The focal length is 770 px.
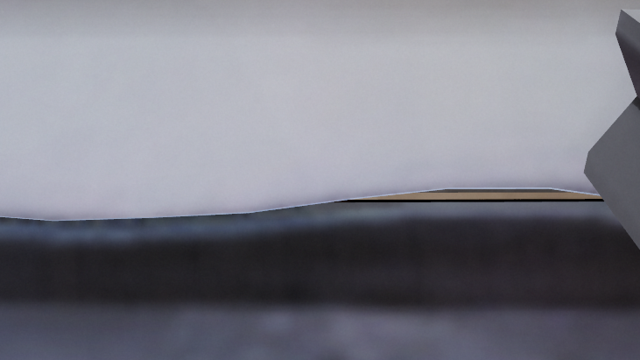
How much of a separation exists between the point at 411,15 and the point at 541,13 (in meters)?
0.029

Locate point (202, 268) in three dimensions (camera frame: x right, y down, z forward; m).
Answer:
(-0.027, 0.020, 0.173)

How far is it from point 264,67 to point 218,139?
2.0 centimetres

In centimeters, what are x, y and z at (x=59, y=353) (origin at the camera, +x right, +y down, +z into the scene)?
(-5.8, 3.9, 17.0)

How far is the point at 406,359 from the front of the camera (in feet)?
0.547

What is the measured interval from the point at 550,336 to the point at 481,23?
71mm

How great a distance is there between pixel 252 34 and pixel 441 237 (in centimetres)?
6.3

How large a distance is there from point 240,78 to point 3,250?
0.221 ft

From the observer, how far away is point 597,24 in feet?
0.569

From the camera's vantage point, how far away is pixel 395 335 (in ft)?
0.551

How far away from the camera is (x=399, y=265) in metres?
0.171

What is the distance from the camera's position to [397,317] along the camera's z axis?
0.554ft

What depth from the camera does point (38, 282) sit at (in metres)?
0.174

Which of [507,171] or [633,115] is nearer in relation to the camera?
[633,115]

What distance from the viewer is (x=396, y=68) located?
0.174 meters

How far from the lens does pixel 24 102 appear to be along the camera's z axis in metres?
0.176

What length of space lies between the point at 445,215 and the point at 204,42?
6.8 centimetres

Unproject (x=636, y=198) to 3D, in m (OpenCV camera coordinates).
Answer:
(0.035, 0.002, 0.086)

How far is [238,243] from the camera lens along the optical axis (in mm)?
174
